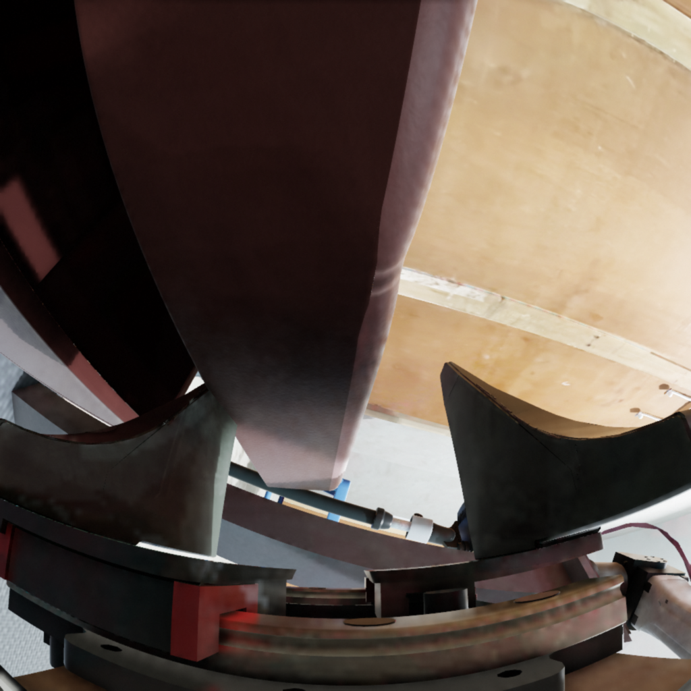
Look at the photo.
Prompt: i need the depth for the spot at pixel (339, 488)
Give it in centimetres. Digits only.
Response: 117.7

Prompt: Can you tell if the spot at pixel (550, 252) is closer to the camera than the spot at pixel (410, 523)?
Response: Yes.

Prompt: Estimate the real-world distance between the spot at pixel (414, 249) and the spot at pixel (410, 523). Give it in centimetres. Digits only.
Response: 57.9

